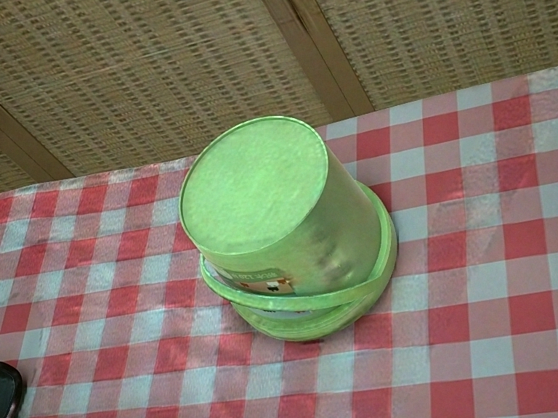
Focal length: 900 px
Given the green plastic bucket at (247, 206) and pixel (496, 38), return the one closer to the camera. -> The green plastic bucket at (247, 206), by the look of it.
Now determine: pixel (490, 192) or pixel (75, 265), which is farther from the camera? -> Farther: pixel (75, 265)
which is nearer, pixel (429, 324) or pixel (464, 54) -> That's pixel (429, 324).
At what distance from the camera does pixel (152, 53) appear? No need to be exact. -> It's roughly 1.21 meters from the lens.
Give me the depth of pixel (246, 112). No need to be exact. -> Around 1.31 meters.
